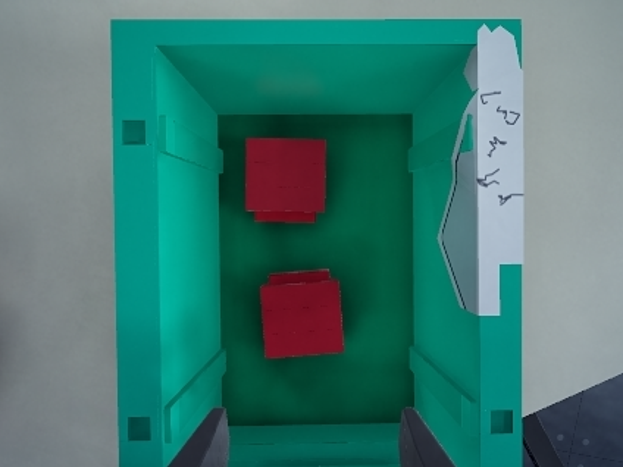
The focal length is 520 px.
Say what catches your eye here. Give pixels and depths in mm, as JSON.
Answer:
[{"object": "red block", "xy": [285, 171], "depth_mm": 206}]

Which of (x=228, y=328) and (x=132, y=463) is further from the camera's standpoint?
(x=228, y=328)

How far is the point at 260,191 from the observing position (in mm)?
206

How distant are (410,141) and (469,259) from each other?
3.22 inches

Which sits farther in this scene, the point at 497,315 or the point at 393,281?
the point at 393,281

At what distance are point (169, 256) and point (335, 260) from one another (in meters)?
0.085

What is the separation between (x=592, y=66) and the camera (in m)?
0.226

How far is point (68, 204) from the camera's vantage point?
0.743 feet

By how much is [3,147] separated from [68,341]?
0.088m

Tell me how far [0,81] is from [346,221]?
0.525ft

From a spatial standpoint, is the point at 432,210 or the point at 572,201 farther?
the point at 572,201

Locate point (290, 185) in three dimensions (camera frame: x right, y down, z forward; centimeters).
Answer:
(-0.8, -1.9, 20.6)

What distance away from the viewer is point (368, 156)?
0.733 ft

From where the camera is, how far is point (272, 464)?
20.2 cm

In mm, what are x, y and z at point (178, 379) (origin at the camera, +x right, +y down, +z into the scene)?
(-43, 47, 167)

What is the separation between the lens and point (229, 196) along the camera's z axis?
0.223m

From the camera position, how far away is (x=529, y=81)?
0.740 ft

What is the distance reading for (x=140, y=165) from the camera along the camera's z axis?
0.489 ft
